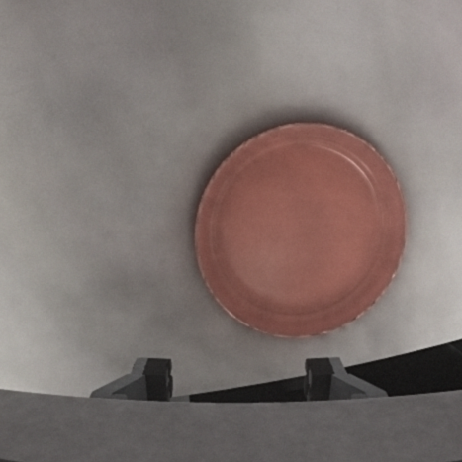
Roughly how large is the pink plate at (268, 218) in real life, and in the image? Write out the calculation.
Real size ~ 20.1 cm
Edge pixels: (300, 122), (300, 337)
Size in the image = 337 - 122 = 215 px
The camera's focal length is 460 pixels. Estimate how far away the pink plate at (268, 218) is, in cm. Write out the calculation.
Depth = focal length * real size / size in the image = 460 * 20.1 / 215 = 43.0 cm
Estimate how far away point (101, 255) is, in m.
0.413
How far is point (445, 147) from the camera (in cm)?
43.0
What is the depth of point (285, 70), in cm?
39.3
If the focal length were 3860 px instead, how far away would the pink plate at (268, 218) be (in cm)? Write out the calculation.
Depth = focal length * real size / size in the image = 3860 * 20.1 / 215 = 360.9 cm
